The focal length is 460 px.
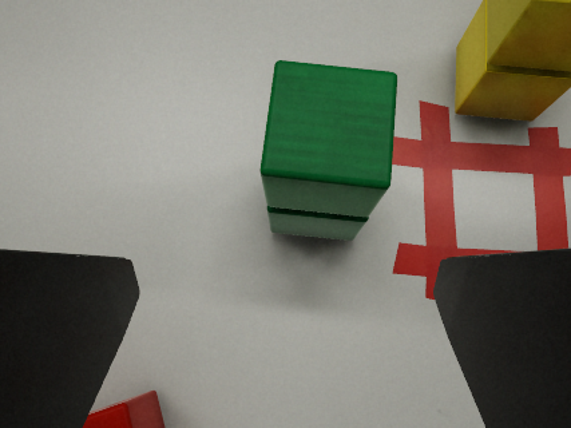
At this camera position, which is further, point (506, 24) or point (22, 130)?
point (22, 130)

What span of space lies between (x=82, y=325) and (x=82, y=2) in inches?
11.55

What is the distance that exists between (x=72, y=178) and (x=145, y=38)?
4.06 inches

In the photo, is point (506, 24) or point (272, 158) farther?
point (506, 24)

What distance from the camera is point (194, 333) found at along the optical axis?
10.07 inches

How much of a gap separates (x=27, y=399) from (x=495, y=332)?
78 millimetres

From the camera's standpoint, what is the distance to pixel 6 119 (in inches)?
11.41

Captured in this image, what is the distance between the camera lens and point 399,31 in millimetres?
301

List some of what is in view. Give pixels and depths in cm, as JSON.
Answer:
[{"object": "yellow block", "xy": [482, 82], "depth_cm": 24.7}, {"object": "green block", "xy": [308, 158], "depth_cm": 17.4}]

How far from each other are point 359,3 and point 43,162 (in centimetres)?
22.6

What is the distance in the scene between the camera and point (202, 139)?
0.284 meters

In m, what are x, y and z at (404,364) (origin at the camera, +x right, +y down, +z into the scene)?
(0.065, 0.082, 0.250)

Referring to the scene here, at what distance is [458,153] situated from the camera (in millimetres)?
279

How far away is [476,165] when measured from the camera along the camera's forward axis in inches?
10.91

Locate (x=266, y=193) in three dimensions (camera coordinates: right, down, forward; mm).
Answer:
(-8, -9, 197)

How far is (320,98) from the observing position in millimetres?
180

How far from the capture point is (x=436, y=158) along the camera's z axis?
279 millimetres

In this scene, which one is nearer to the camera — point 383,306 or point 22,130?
point 383,306
